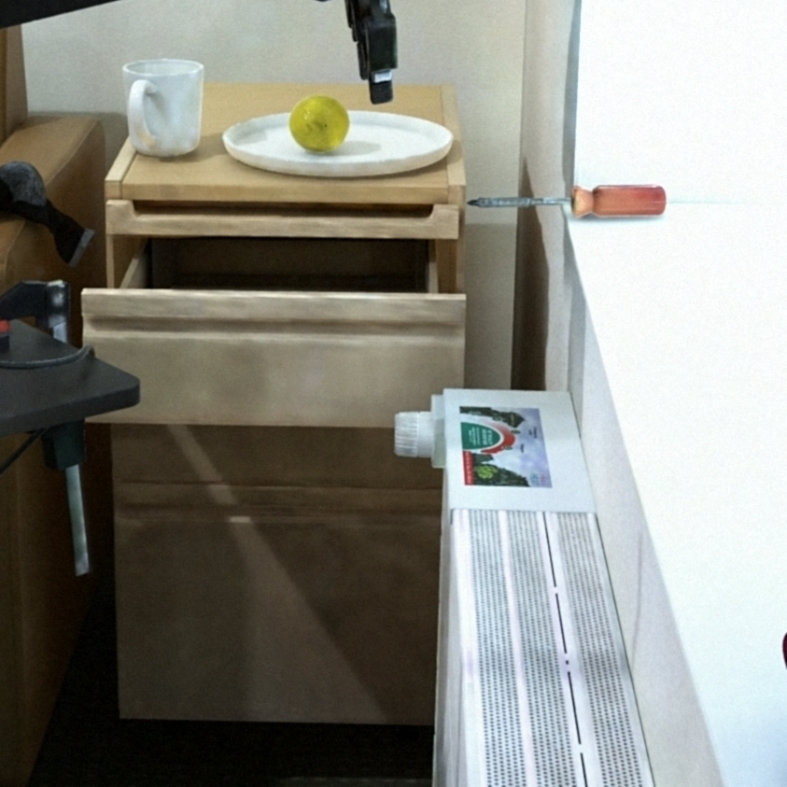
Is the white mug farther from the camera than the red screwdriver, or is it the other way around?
the white mug
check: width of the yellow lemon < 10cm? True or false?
true
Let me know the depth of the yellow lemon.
240cm
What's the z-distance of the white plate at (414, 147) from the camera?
246cm
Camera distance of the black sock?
231cm
